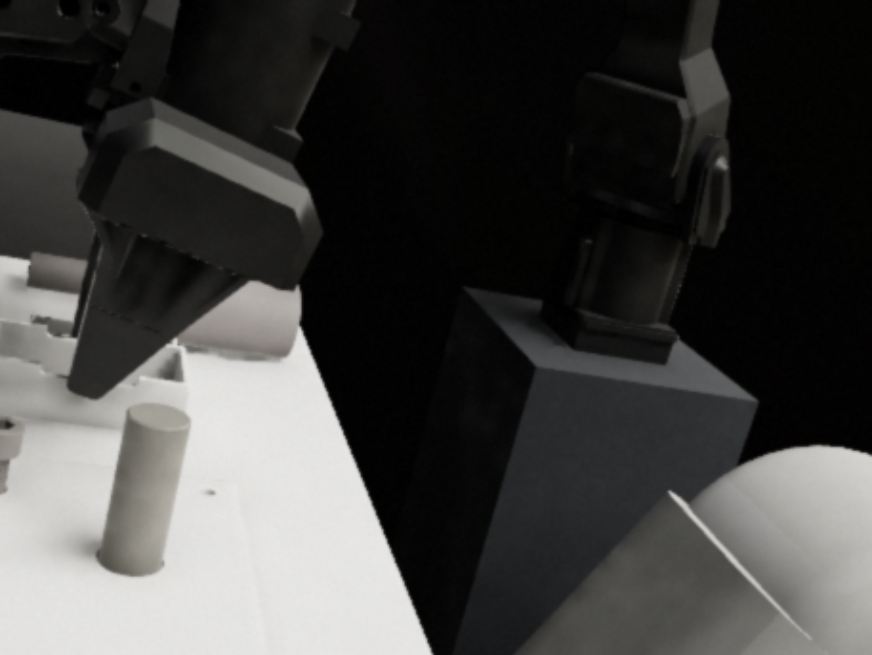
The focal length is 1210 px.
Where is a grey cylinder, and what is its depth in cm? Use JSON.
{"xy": [123, 535], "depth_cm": 30.6}
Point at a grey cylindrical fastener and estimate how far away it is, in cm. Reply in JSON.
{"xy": [0, 445], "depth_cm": 32.4}
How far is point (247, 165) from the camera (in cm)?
31.7
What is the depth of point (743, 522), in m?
0.528
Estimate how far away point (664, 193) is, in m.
0.654
